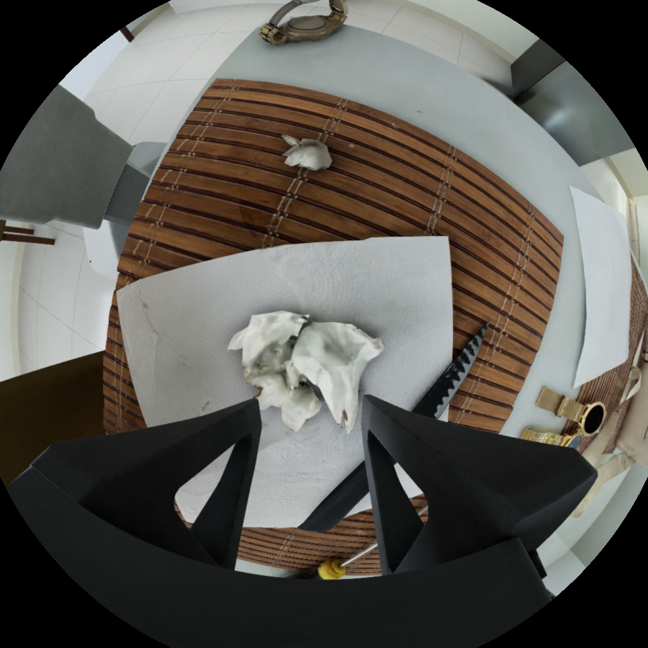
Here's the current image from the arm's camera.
Along the camera's viewing axis, the crumpled off-white chunk at (338, 360) is 12.2 centimetres out.
The distance of the black serrated knife at (328, 519) from the crumpled off-white chunk at (338, 360) is about 12.4 centimetres.
Measured point to point, the small off-white jagged fragment at (312, 149) and the white paper towel at (602, 329) are 33.5 centimetres apart.
Relative to the camera, the gold mesh band watch at (569, 409) sits at a depth of 16.1 centimetres.
The white paper towel at (602, 329) is at a depth of 14.8 centimetres.
The z-distance from the camera to pixel (255, 474) is 14.0 centimetres.
The picture puts the black serrated knife at (328, 519) at a depth of 13.9 centimetres.
